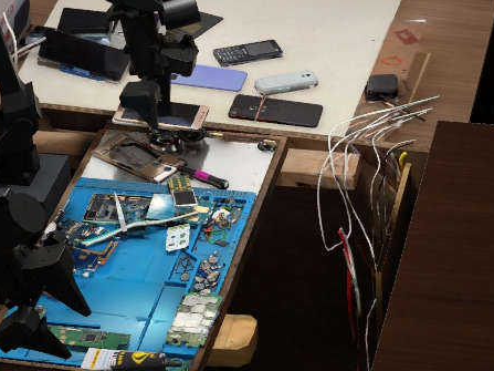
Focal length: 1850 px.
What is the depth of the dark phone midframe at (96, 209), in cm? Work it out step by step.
Physical span ≈ 5.1 cm
Opposite edges: (86, 209), (117, 209)
Span in the image = 117 − 86 = 31 px
Distance from the camera = focal length × physical span / span in the image = 1850 × 5.1 / 31 = 304.4 cm
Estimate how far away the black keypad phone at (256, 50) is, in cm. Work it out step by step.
Physical span ≈ 12.6 cm
Opposite edges: (215, 58), (280, 47)
Span in the image = √((280 − 215)² + (58 − 47)²) = 66 px
Distance from the camera = focal length × physical span / span in the image = 1850 × 12.6 / 66 = 353.2 cm
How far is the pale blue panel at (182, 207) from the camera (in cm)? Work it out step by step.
Physical span ≈ 10.5 cm
Opposite edges: (150, 204), (212, 211)
Span in the image = √((212 − 150)² + (211 − 204)²) = 62 px
Distance from the camera = focal length × physical span / span in the image = 1850 × 10.5 / 62 = 313.3 cm
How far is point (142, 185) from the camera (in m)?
3.126
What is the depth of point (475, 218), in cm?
300.8
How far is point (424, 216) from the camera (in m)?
3.021
